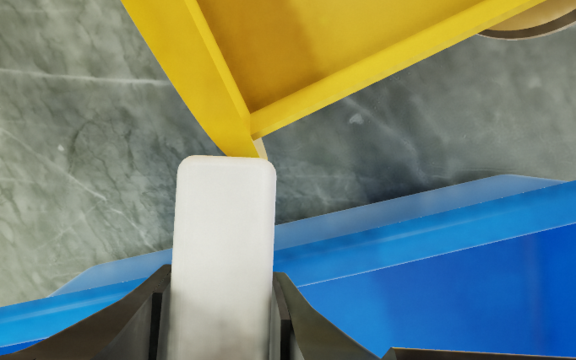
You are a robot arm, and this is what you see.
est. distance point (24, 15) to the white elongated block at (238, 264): 258 mm
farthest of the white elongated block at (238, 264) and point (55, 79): point (55, 79)
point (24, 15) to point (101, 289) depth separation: 80 mm
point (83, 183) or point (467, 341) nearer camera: point (83, 183)
